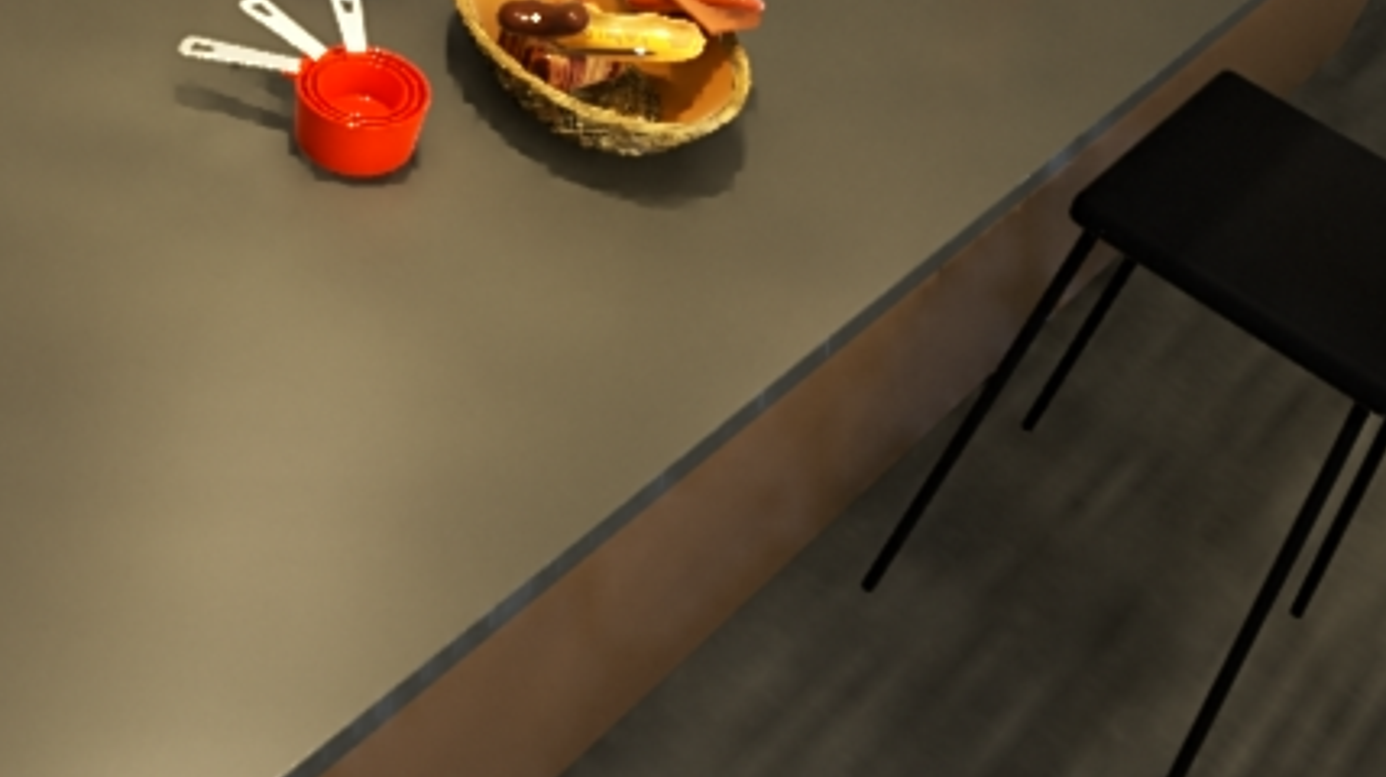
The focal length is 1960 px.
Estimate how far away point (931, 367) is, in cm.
236.2
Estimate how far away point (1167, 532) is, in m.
2.50
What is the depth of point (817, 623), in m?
2.26
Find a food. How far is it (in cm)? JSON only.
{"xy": [558, 33], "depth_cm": 141.1}
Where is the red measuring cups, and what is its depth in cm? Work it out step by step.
Location: (348, 98)
Endpoints: (242, 3), (414, 143)
Size in the image = sqrt((414 - 242)**2 + (143 - 3)**2) = 222 px
Real size ~ 16.0 cm
Depth = focal length * real size / size in the image = 1960 * 16.0 / 222 = 141.3 cm
